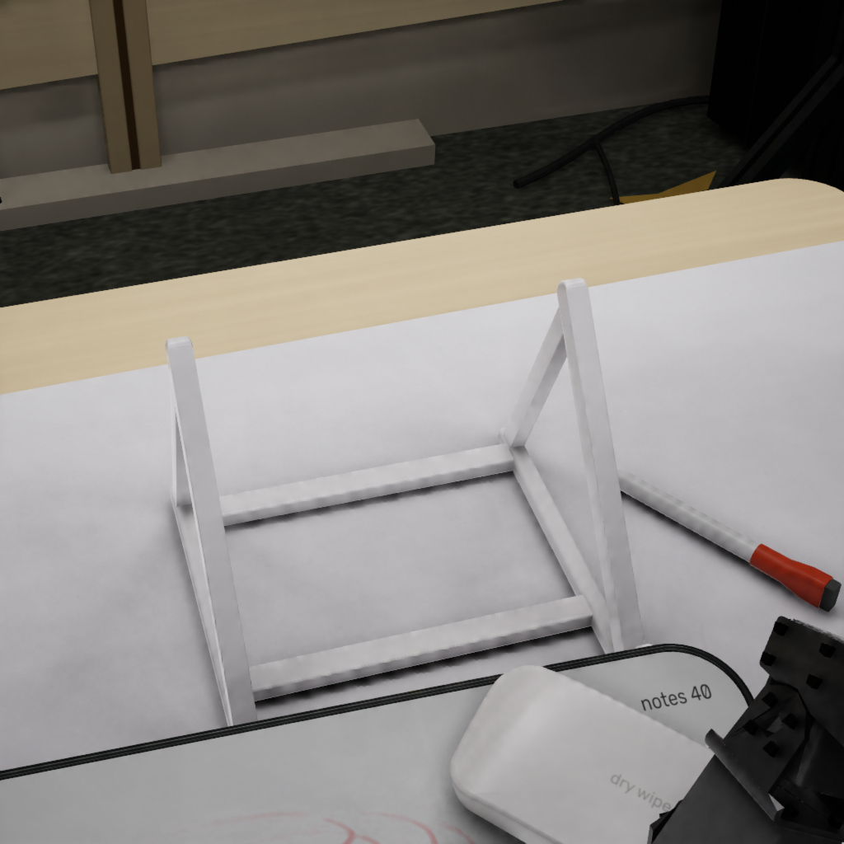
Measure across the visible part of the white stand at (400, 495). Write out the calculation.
True size ~ 20.9 cm
Endpoints: (180, 535), (614, 457)
Size in pixels = sqrt((614 - 180)**2 + (535 - 457)**2) = 441 px
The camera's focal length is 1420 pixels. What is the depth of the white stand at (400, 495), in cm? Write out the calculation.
Depth = focal length * true size / size in pixels = 1420 * 20.9 / 441 = 67.3 cm
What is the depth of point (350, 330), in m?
0.838
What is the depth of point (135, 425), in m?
0.737
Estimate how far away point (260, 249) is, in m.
2.017
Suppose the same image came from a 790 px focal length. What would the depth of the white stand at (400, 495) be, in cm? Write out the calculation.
Depth = focal length * true size / size in pixels = 790 * 20.9 / 441 = 37.4 cm
